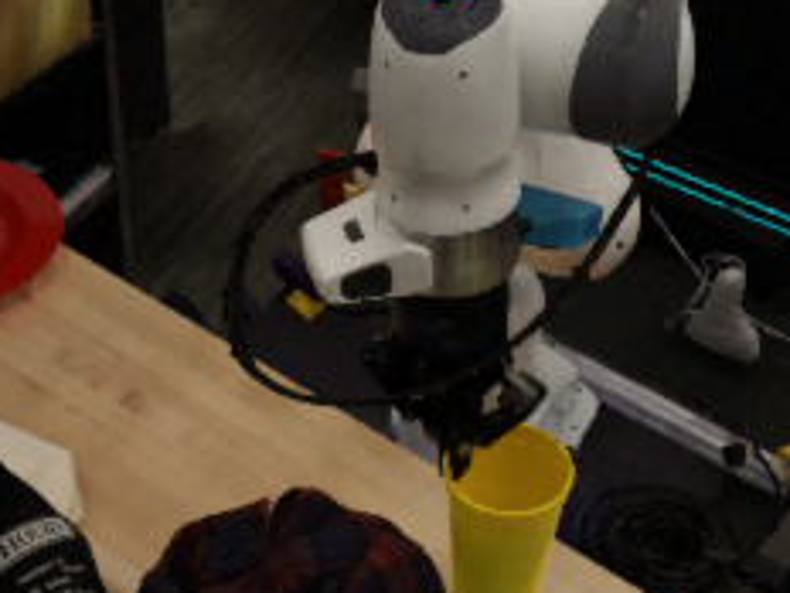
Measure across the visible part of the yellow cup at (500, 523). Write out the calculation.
True size ≈ 7.3 cm
Endpoints: (449, 528), (558, 519)
Apparent size = √((558 - 449)² + (528 - 519)²) = 109 px
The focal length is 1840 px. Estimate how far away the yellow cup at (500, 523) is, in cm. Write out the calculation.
Depth = focal length × true size / apparent size = 1840 × 7.3 / 109 = 123.2 cm
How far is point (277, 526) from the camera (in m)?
1.44
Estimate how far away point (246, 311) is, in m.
2.08
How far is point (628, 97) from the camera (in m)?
1.07
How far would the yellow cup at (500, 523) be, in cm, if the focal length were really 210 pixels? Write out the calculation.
Depth = focal length × true size / apparent size = 210 × 7.3 / 109 = 14.1 cm
